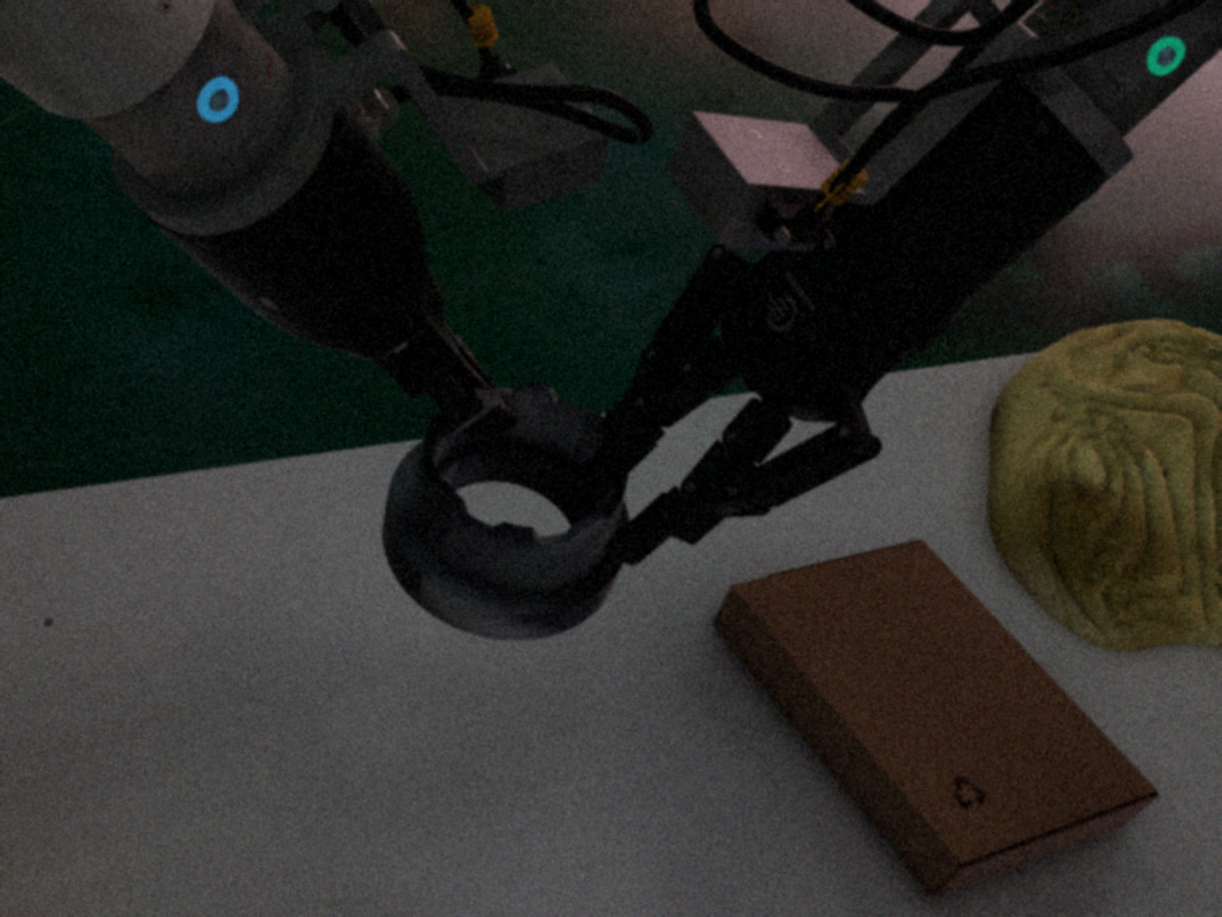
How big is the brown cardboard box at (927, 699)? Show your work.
Physical size ≈ 24.4 cm
Edges: (817, 562), (1051, 853)
Size in the image = √((1051 - 817)² + (853 - 562)²) = 373 px
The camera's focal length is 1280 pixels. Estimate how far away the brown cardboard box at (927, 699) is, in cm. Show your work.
Distance from the camera = focal length · physical size / size in the image = 1280 · 24.4 / 373 = 83.7 cm
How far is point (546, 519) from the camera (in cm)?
95.9
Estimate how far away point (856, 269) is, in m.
0.482
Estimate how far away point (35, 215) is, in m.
2.041
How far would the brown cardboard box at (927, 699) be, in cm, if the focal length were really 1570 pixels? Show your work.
Distance from the camera = focal length · physical size / size in the image = 1570 · 24.4 / 373 = 102.7 cm
